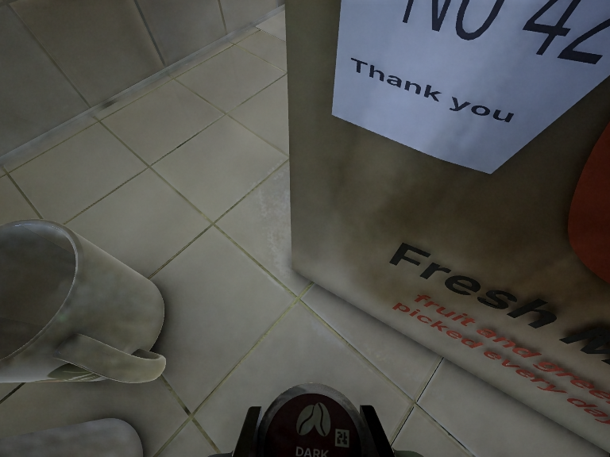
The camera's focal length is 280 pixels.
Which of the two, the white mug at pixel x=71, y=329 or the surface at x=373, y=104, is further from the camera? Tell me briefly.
That's the white mug at pixel x=71, y=329.

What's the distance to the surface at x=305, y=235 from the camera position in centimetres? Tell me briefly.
That's 18.4 cm.

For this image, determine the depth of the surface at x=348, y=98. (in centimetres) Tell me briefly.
Approximately 9.1 cm.

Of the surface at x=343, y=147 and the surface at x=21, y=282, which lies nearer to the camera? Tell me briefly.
The surface at x=343, y=147 is closest.

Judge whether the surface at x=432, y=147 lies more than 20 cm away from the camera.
nope

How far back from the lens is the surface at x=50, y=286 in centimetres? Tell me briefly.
Around 20.0 cm.

